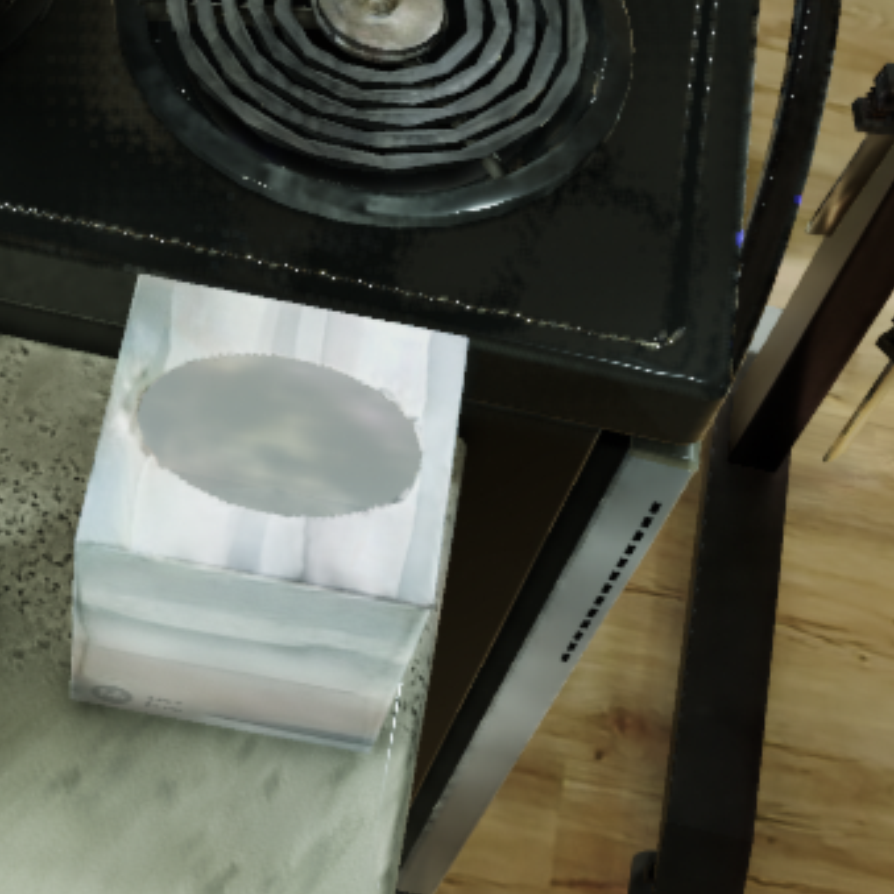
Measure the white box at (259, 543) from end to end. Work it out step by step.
Physical size: about 16.3 cm
Edge pixels: (224, 727), (306, 306)
Size in the image = sqrt((306 - 224)^2 + (727 - 306)^2) = 429 px
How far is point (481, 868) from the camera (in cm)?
159.3
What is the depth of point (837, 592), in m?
1.769
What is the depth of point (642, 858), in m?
1.574
